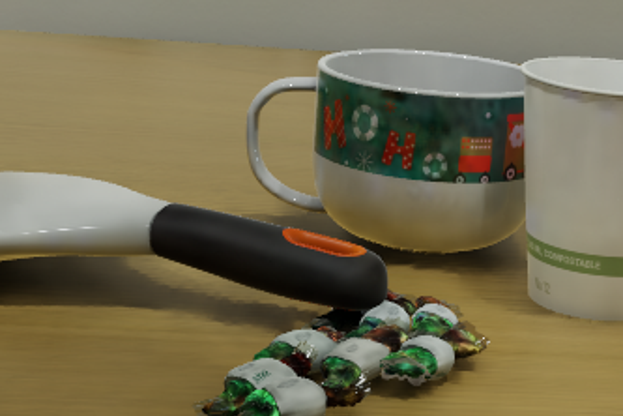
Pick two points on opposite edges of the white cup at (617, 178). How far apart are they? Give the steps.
True size ≈ 12.9 cm
Edges: (617, 59), (617, 320)
Size in the image = 320 - 59 = 261 px
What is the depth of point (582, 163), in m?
0.724
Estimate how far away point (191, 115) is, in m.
1.102
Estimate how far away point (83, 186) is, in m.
0.760
